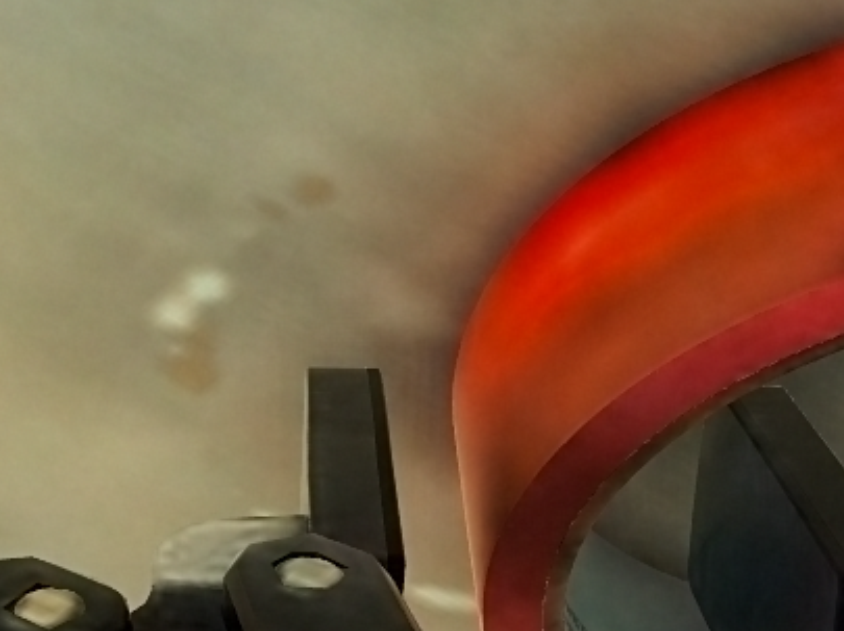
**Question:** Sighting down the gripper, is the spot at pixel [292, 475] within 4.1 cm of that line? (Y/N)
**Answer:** Y.

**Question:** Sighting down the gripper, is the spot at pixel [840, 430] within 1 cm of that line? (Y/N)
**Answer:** N.

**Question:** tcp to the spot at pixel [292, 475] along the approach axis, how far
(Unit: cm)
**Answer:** 1.7 cm.

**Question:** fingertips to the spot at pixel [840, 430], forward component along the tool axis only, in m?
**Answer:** 0.012 m.

